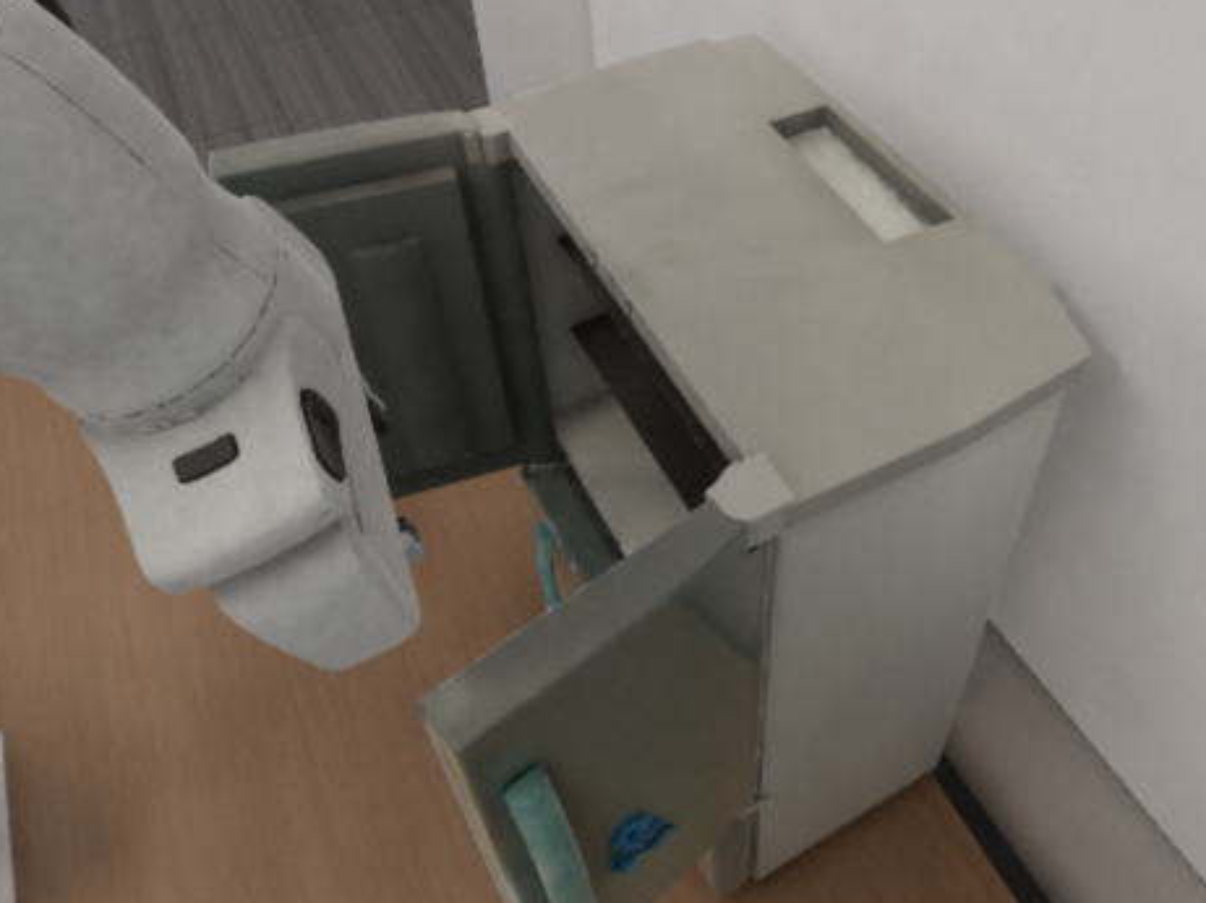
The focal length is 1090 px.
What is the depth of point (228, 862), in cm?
94.1
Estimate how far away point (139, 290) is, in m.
0.315
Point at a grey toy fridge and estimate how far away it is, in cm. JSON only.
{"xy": [773, 322], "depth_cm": 61.5}
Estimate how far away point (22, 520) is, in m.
1.185
